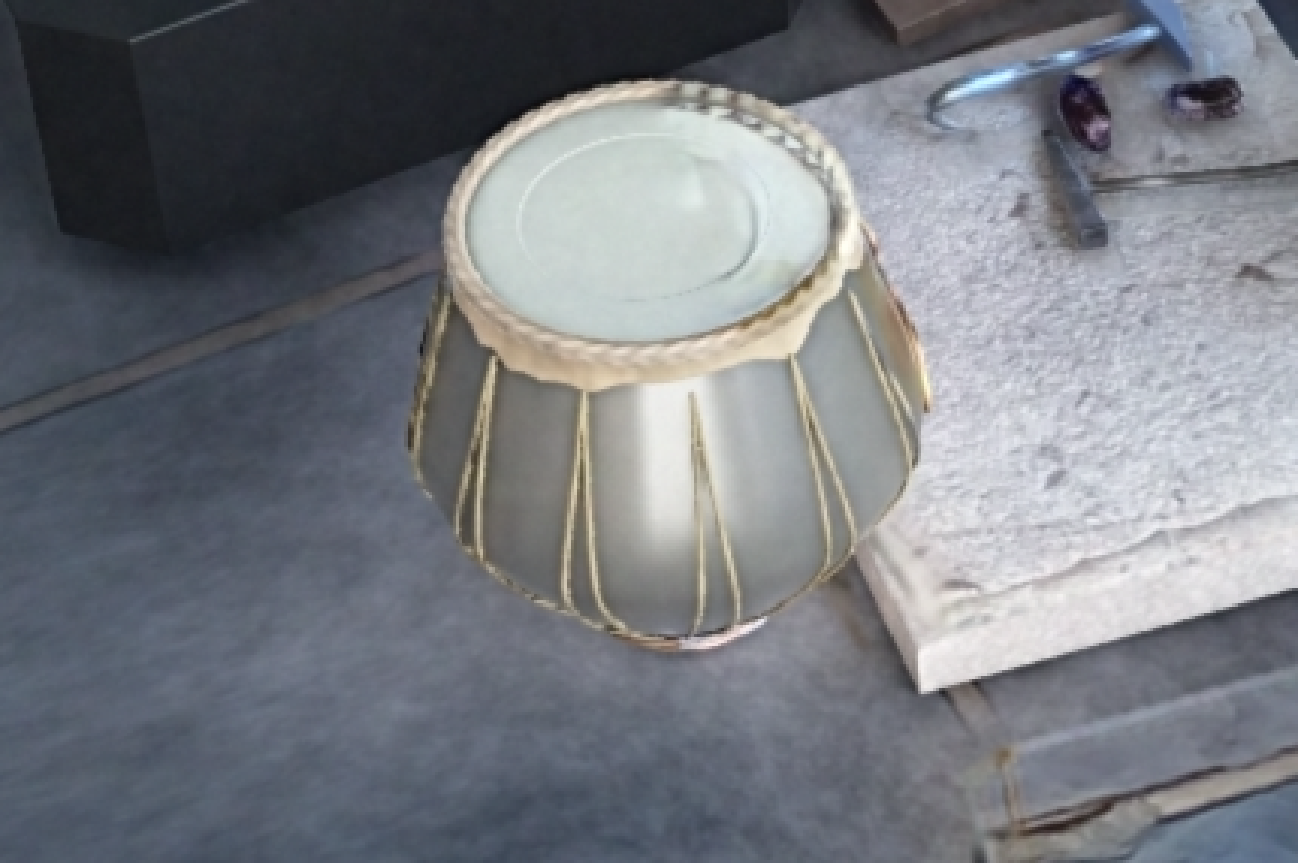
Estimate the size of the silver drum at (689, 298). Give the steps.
Physical size ≈ 36.1 cm
Edge pixels: (622, 642), (730, 90)
Apparent size = √((730 − 622)² + (642 − 90)²) = 562 px
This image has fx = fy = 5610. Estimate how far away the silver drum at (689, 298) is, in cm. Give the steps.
Depth = focal length × physical size ÷ apparent size = 5610 × 36.1 ÷ 562 = 360.4 cm
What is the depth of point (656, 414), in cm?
347.2
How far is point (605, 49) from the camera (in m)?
4.007
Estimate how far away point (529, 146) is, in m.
3.600
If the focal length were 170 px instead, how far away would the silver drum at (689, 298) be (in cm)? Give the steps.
Depth = focal length × physical size ÷ apparent size = 170 × 36.1 ÷ 562 = 10.9 cm
